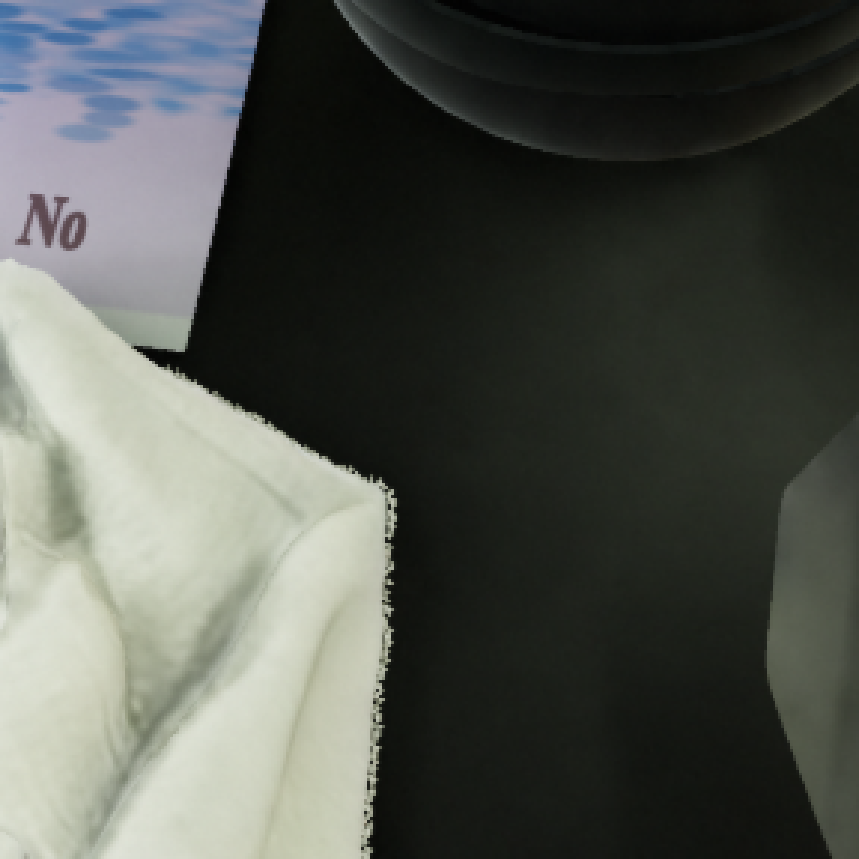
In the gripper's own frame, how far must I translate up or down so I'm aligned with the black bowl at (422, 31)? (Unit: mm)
down by 46 mm
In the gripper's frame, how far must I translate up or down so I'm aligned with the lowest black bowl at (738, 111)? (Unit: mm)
down by 63 mm
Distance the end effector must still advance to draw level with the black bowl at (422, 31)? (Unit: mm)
293 mm
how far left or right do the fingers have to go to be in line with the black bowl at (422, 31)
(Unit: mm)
right by 16 mm
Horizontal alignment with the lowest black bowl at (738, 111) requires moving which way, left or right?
right
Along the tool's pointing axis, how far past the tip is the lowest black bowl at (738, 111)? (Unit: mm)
292 mm
